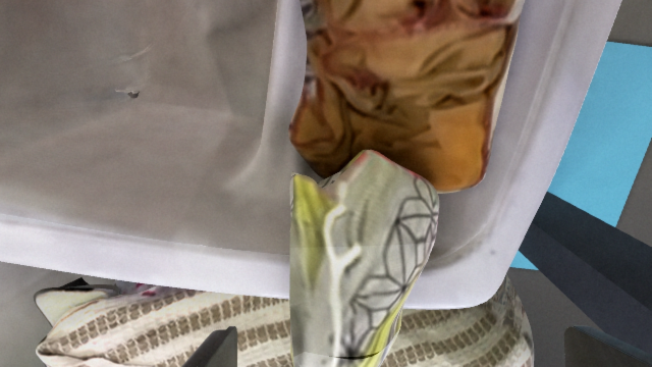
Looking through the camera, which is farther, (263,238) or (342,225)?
(263,238)

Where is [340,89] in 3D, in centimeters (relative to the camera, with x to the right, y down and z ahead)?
(0.8, -5.0, 17.7)

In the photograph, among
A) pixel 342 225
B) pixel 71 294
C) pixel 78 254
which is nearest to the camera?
pixel 342 225

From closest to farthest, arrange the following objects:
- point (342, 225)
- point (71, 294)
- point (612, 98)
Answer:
point (342, 225), point (71, 294), point (612, 98)

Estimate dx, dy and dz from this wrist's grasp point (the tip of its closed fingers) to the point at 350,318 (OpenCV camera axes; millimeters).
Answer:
(-8, 12, 52)

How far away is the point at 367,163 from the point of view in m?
0.174

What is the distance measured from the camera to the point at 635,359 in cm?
6.8

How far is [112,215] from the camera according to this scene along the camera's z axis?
0.709 ft

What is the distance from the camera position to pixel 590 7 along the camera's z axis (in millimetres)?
155

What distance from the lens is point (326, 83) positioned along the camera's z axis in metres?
0.179

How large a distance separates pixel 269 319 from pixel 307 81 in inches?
10.68

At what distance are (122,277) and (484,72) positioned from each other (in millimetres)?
233

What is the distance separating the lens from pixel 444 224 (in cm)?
19.7

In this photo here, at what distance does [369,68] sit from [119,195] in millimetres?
194

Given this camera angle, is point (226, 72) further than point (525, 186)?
Yes

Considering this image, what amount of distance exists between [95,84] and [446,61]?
14.93 inches

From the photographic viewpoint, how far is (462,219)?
0.192 meters

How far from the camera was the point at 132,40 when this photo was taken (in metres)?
0.405

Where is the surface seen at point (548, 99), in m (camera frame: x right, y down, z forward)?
(0.110, -0.042, 0.167)

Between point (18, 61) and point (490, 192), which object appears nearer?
point (490, 192)

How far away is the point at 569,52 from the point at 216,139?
1.018 ft

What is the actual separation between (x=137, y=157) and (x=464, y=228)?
273 millimetres

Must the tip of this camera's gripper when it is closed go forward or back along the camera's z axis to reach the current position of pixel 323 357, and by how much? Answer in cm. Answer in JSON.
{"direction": "forward", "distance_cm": 5.5}

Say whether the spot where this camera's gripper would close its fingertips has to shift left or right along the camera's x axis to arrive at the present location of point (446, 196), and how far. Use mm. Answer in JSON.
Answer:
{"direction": "right", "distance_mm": 49}

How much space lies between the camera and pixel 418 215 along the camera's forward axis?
165 millimetres

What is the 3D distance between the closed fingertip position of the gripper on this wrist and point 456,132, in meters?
0.114

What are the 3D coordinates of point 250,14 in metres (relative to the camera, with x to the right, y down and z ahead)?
(-0.091, -0.202, 0.404)
